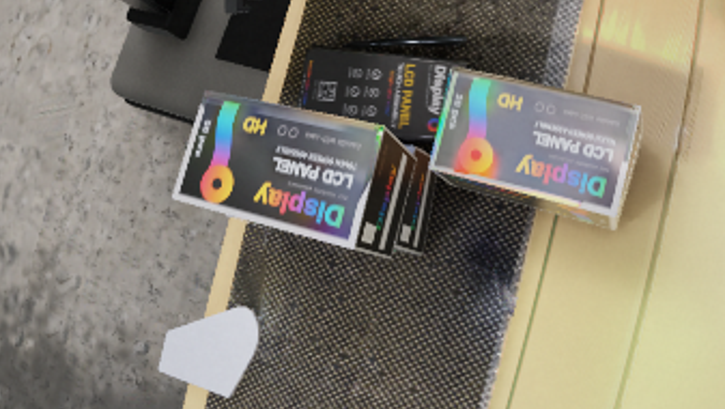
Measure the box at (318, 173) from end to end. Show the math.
Real size ≈ 20.1 cm
Endpoints: (189, 138), (406, 197)
Apparent size = √((406 − 189)² + (197 − 138)²) = 225 px
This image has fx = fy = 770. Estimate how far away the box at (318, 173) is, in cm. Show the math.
Distance from the camera = focal length × real size ÷ apparent size = 770 × 20.1 ÷ 225 = 68.8 cm
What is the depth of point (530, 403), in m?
0.75
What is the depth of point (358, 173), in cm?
61.8
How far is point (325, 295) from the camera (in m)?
0.83
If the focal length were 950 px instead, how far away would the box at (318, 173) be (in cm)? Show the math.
Distance from the camera = focal length × real size ÷ apparent size = 950 × 20.1 ÷ 225 = 84.9 cm
